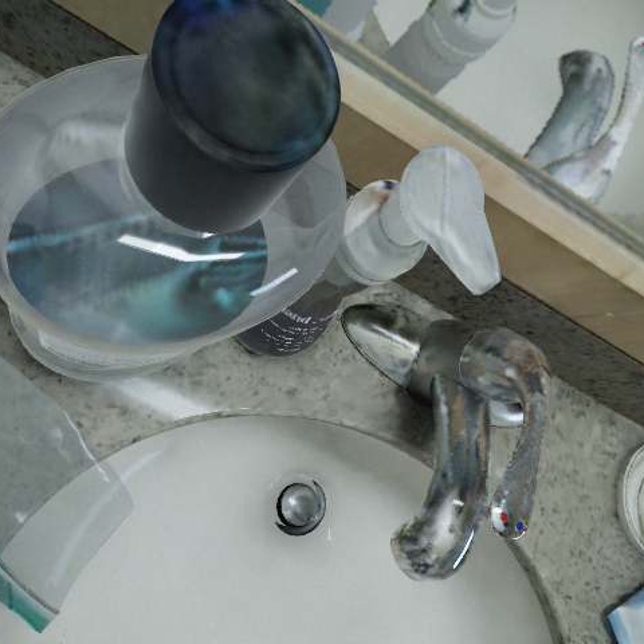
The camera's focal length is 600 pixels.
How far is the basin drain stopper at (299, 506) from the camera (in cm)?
51.4
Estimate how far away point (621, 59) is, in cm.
22.2
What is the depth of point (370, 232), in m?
0.252
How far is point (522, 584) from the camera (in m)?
0.482
